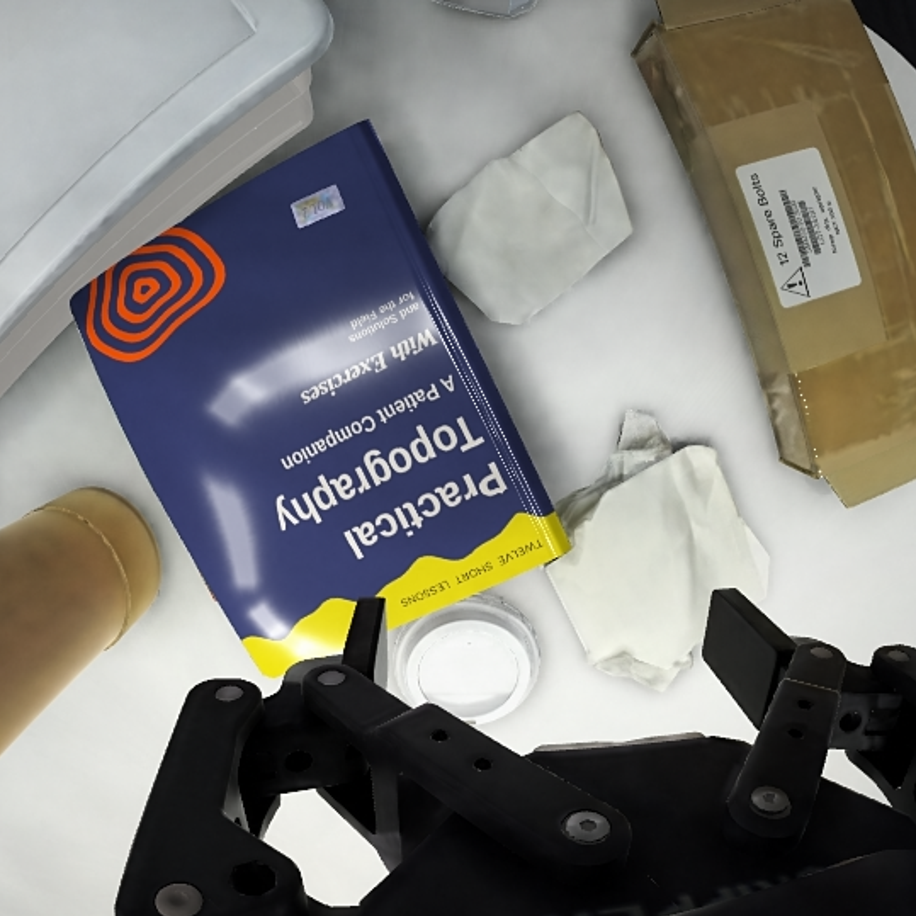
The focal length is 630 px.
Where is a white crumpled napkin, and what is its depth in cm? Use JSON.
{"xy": [655, 525], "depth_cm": 34.8}
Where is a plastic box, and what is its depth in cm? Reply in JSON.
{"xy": [140, 221], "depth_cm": 25.7}
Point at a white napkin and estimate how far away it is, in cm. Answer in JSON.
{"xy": [544, 209], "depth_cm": 31.6}
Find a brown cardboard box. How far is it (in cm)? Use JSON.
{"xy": [819, 145], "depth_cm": 25.4}
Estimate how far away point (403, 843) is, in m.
0.09
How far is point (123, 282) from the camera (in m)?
0.28
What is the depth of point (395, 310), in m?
0.29
